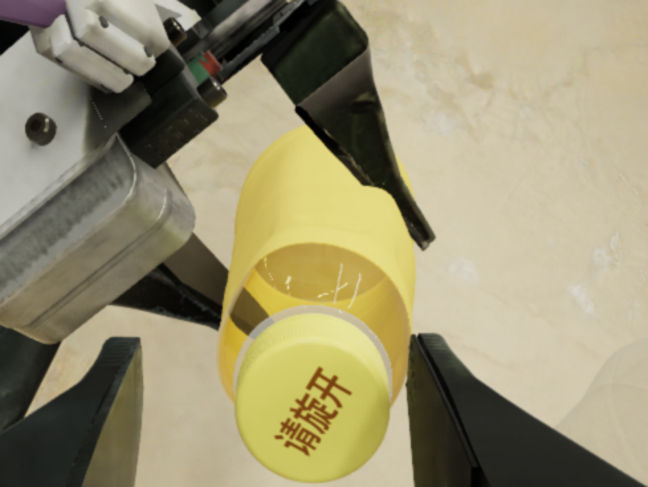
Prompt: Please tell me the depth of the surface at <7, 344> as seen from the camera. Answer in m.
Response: 0.513 metres

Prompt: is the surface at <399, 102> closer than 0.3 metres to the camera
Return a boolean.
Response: false

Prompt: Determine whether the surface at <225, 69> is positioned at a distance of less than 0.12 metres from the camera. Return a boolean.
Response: false

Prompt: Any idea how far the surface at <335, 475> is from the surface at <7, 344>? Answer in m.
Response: 0.337 metres

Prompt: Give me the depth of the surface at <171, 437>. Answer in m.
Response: 0.494 metres

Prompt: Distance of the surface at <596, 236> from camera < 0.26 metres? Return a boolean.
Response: false

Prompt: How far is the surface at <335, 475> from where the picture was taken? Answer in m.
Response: 0.212 metres

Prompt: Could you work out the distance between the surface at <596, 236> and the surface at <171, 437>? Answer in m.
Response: 0.292 metres

